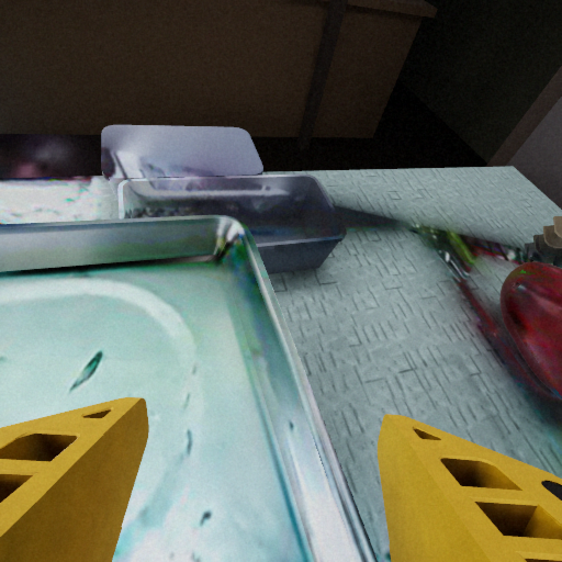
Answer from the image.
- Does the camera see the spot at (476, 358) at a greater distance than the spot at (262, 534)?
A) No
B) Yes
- B
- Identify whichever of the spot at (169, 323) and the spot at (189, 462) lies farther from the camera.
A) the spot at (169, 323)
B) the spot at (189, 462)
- A
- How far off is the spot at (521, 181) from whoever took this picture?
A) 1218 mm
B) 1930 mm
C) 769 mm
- C
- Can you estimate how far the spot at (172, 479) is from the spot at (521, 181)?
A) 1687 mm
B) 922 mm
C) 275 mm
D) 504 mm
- B
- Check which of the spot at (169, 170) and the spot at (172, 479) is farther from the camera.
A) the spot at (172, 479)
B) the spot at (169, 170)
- B
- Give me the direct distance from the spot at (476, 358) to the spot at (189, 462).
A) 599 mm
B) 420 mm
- B
